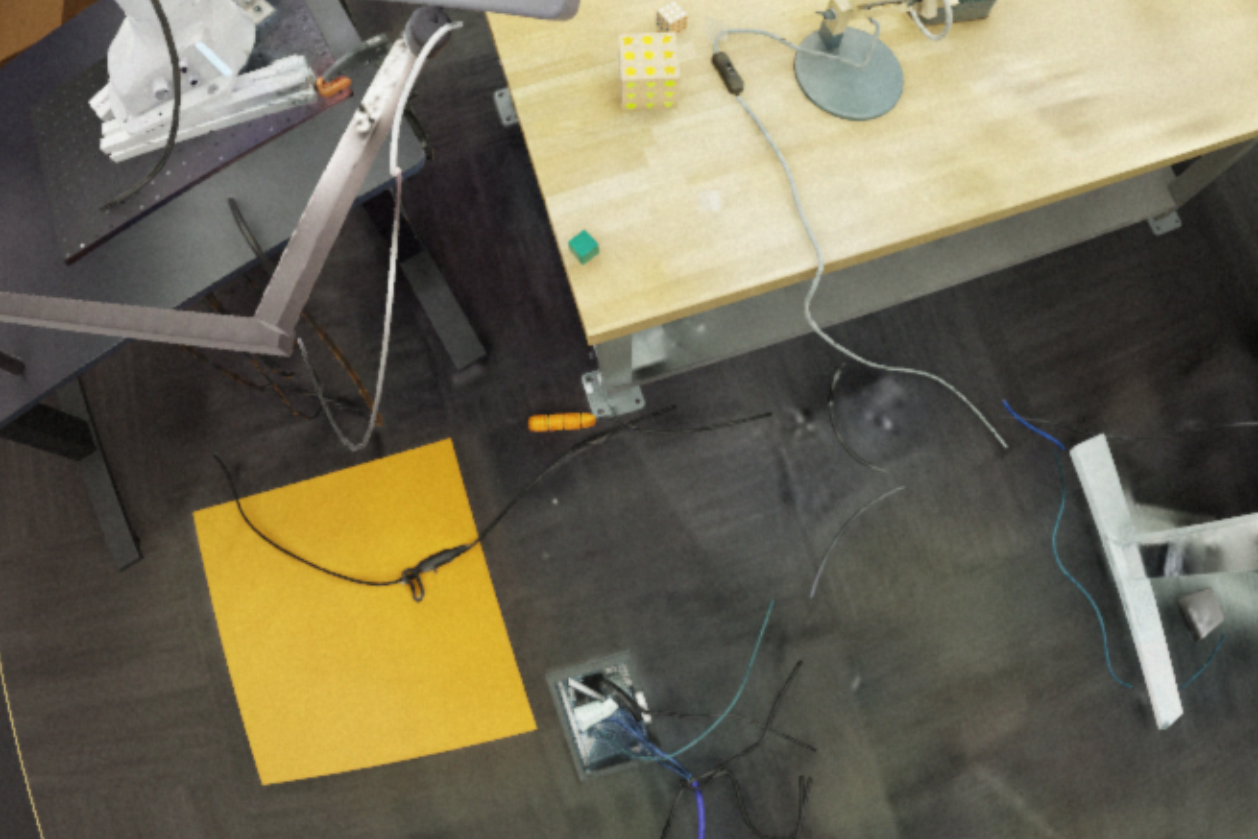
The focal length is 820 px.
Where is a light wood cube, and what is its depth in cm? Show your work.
Location: (657, 89)
Endpoints: (647, 33), (650, 109)
Apparent span = √((650 - 647)² + (109 - 33)²) = 76 px
Real span ≈ 9.5 cm
Distance from the camera = focal length × real span / apparent span = 820 × 9.5 / 76 = 102.5 cm
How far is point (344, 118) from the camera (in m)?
0.982
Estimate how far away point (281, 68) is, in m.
0.951
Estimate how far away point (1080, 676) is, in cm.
138.2
